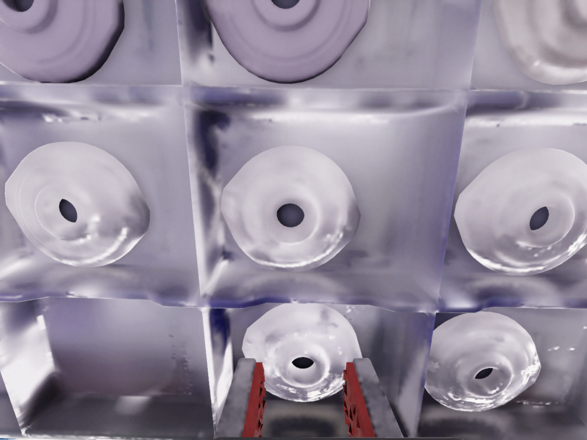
Gripper pointing at pixel 473,406 with under 37 millimeters of offset from its axis? Reply YES or NO.
NO
Gripper pointing at pixel 556,134 with under 50 millimeters of offset from its axis? Reply YES or NO.
NO
Gripper pointing at pixel 572,150 with under 50 millimeters of offset from its axis? Reply YES or NO.
NO
